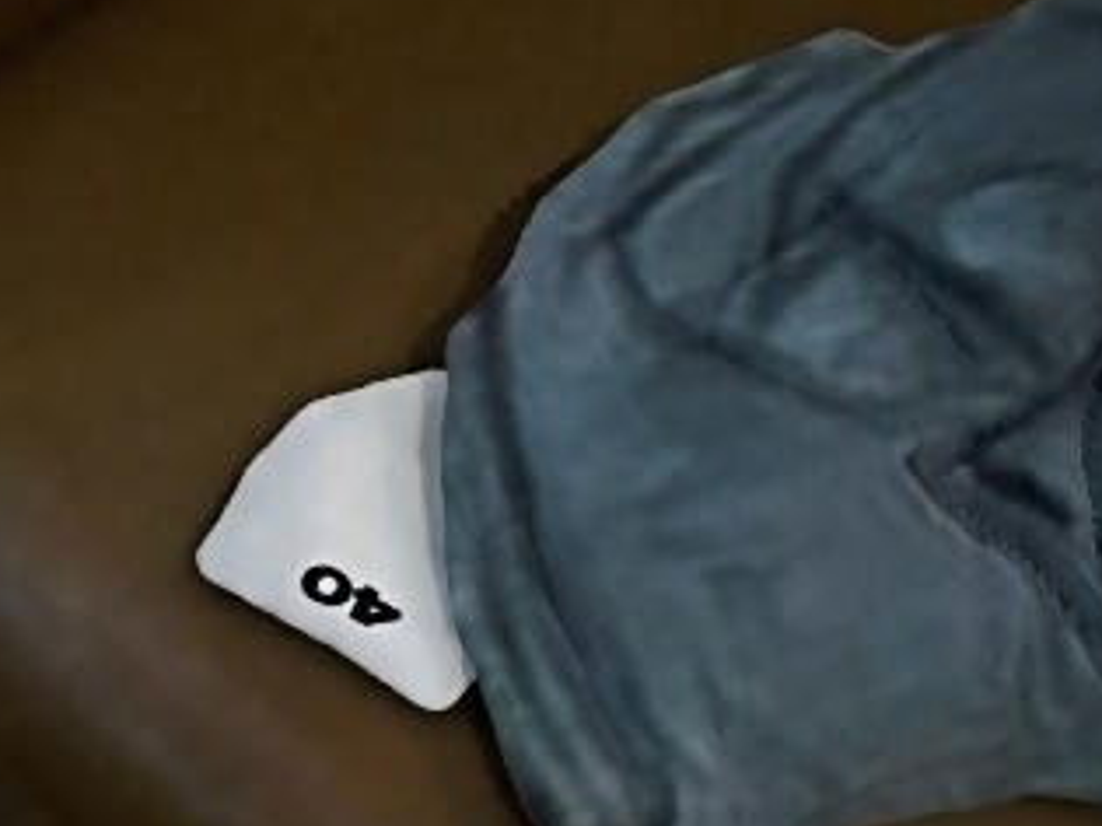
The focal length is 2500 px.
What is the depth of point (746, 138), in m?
0.680
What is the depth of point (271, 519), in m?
0.659
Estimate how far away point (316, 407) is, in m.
0.681
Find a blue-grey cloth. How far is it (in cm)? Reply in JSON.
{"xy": [725, 533], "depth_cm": 59.9}
